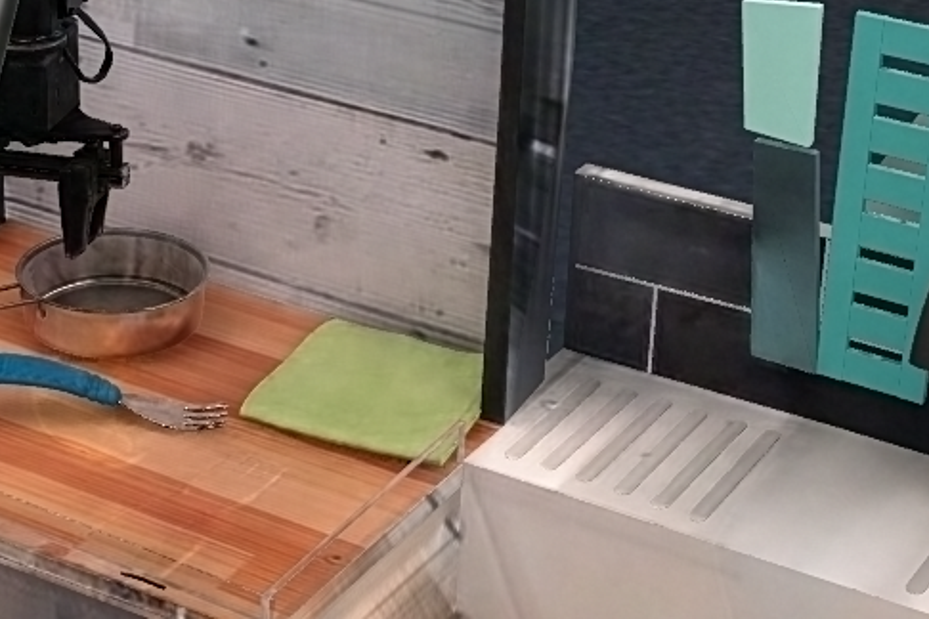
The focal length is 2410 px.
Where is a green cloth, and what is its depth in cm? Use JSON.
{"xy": [432, 384], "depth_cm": 116.8}
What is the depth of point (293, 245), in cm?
123.7
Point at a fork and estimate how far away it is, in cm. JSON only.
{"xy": [81, 379], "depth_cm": 112.6}
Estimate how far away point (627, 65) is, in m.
3.070
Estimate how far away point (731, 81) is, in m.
3.034
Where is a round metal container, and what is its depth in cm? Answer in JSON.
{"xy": [94, 300], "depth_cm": 124.3}
